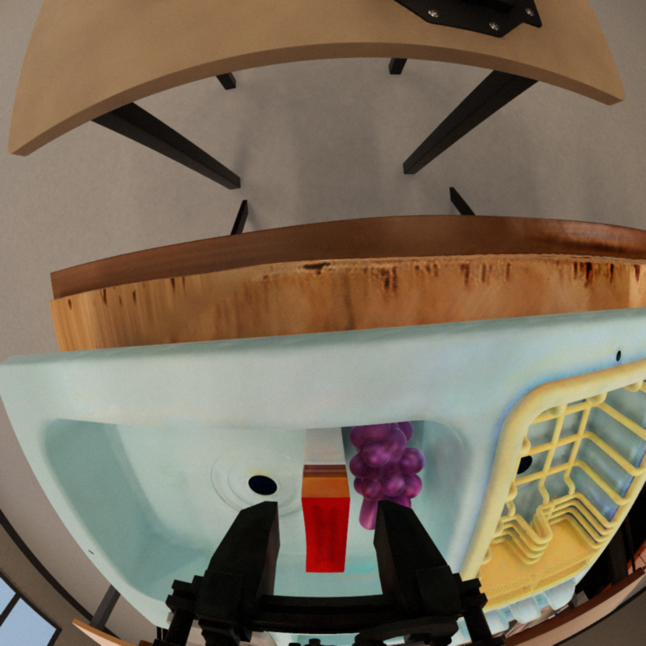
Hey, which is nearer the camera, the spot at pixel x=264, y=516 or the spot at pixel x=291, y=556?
The spot at pixel x=264, y=516

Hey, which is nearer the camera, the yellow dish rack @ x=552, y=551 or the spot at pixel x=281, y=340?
The spot at pixel x=281, y=340

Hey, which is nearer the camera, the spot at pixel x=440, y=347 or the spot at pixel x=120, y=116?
The spot at pixel x=440, y=347

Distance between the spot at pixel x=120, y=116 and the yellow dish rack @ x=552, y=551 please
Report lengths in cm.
60.7 centimetres

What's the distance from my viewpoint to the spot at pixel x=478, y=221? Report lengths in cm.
17.0 centimetres

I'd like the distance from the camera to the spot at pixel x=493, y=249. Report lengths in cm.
17.4 centimetres

